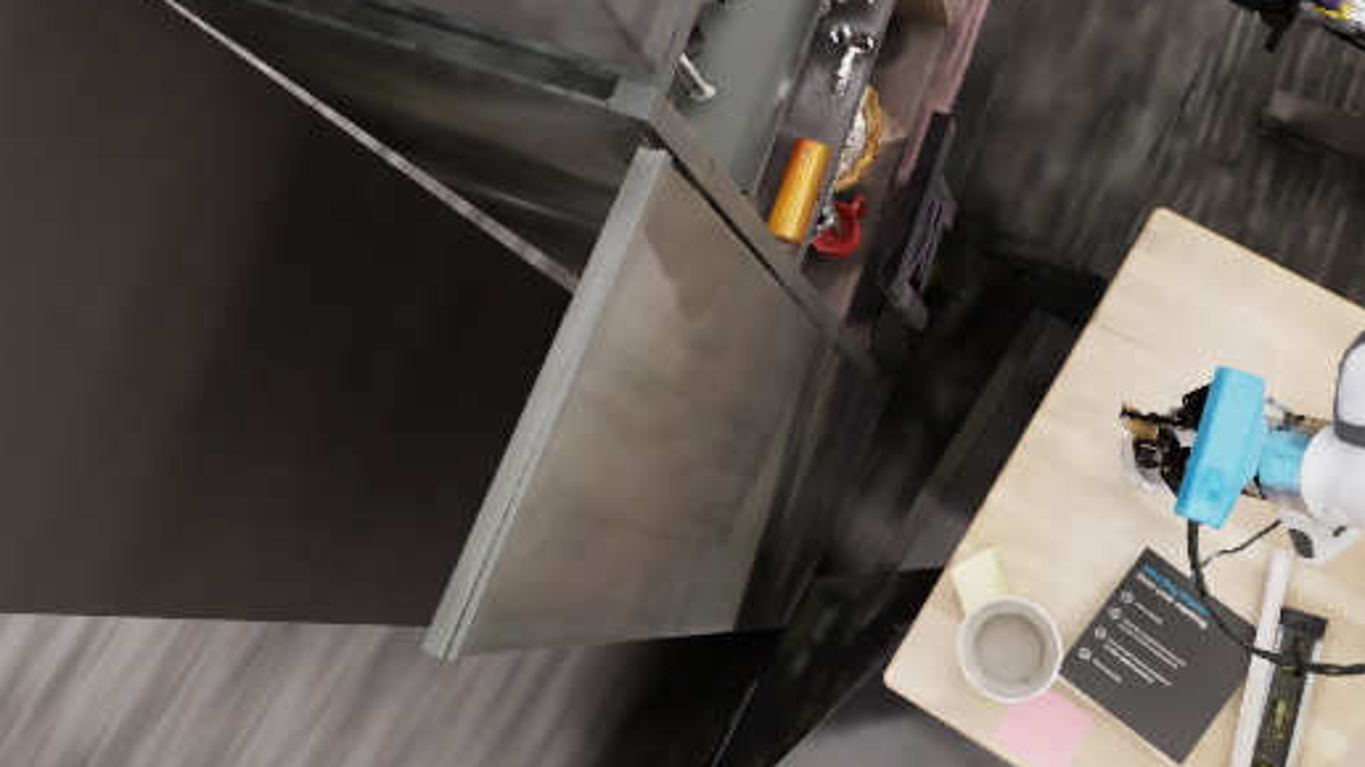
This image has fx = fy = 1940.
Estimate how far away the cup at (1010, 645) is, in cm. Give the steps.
True span ~ 10.5 cm
Endpoints: (1010, 595), (1010, 702)
Span in the image = 702 - 595 = 107 px
Distance = focal length * true span / span in the image = 1940 * 10.5 / 107 = 190.4 cm
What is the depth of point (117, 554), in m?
1.874
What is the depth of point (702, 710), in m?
3.097
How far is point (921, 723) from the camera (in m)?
2.997
